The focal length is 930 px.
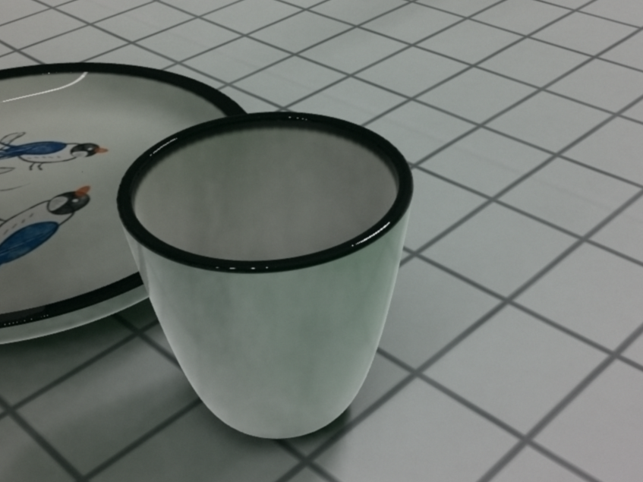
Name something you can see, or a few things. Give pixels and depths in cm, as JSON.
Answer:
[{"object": "white cup", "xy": [301, 294], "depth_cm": 21.1}]

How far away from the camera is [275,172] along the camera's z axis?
10.61 inches

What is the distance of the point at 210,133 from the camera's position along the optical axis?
0.852ft

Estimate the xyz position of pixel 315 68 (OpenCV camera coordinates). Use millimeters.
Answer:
(-3, -86, 462)

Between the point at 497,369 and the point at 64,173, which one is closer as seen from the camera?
the point at 497,369

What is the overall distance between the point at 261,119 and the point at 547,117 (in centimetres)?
19.2

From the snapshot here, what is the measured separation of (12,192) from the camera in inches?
14.34

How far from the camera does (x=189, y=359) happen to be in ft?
0.781

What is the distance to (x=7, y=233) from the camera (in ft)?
1.118

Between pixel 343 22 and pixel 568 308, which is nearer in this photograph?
pixel 568 308

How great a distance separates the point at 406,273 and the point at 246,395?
10.3cm

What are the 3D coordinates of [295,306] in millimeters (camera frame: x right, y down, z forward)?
(-6, 15, 213)

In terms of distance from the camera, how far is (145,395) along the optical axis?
279 mm

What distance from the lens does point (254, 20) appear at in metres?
0.516

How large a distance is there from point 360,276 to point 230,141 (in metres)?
0.068

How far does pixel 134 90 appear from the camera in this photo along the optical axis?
1.361 ft

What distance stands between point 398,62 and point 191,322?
274mm

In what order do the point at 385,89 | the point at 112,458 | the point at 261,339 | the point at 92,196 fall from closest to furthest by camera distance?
the point at 261,339 → the point at 112,458 → the point at 92,196 → the point at 385,89
